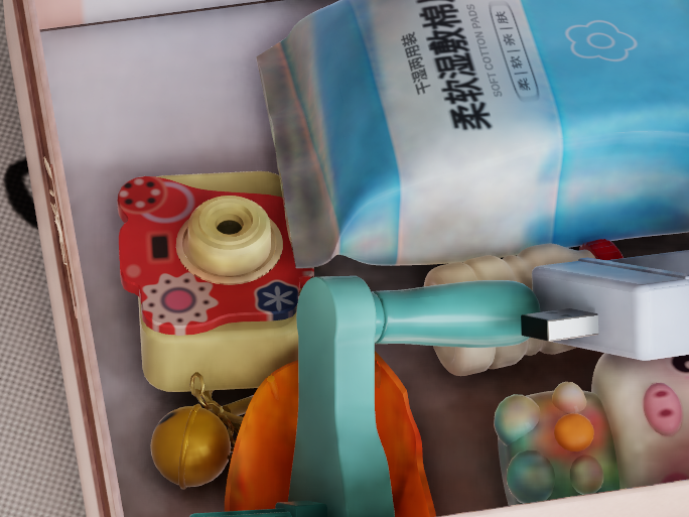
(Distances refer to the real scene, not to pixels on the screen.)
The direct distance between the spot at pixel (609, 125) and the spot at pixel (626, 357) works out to 58 mm.
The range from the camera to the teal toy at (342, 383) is 838 mm.
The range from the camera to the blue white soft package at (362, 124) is 884 mm.
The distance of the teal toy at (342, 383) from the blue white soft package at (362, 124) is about 75 mm.
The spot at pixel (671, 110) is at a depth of 882 mm.
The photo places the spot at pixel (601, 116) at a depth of 877 mm.
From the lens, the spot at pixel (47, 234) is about 873 mm away.
